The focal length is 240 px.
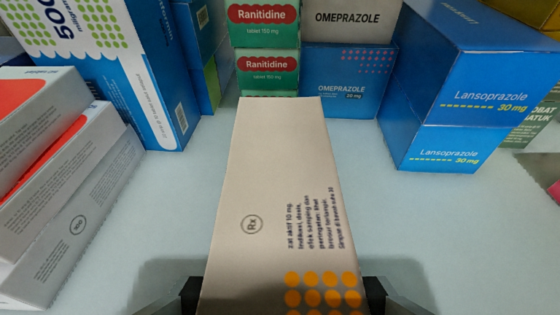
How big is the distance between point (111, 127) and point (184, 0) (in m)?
0.130

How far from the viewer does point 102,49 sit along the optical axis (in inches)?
7.48

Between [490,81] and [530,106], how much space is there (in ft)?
0.146

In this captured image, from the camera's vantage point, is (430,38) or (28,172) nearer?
(28,172)

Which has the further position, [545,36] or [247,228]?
[545,36]

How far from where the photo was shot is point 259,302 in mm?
109

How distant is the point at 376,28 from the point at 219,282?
0.840ft

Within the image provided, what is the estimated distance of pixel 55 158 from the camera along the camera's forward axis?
0.161 metres

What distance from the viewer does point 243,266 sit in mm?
121

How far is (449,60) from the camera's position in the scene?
0.551 ft

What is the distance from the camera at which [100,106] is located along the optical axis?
200 millimetres

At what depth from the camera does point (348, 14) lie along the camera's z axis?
0.234 metres

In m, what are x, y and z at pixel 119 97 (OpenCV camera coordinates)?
(-0.145, -0.054, 0.221)

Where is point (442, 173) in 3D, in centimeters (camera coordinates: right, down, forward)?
(16.1, 1.6, 24.3)

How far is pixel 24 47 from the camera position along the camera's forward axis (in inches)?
7.62

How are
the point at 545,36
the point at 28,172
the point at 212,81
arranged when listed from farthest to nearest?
the point at 212,81 > the point at 545,36 > the point at 28,172

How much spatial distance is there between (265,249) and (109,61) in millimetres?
194
